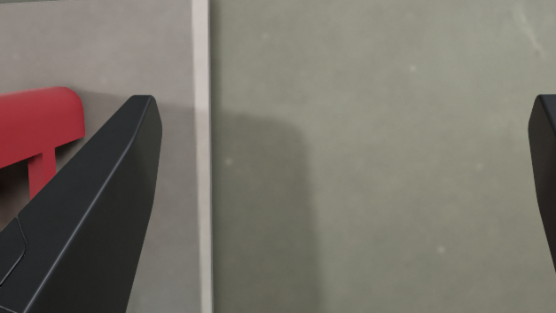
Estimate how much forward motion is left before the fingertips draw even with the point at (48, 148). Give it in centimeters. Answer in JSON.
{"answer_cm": 24}

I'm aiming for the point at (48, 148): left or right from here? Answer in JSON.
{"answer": "left"}

